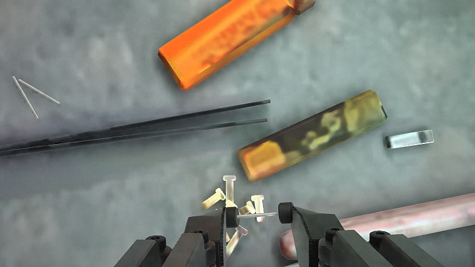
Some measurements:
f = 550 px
longest dimension the speckled lighter at (373, 114)
Use centimeters. Round it. 7 cm
Give me the direct distance from the small black cylinder at (232, 219) to the speckled lighter at (373, 114). Use centimeters. Round it. 9 cm
Tell me the width of the speckled lighter at (373, 114) in the real world. Use centimeters. Round it. 2 cm
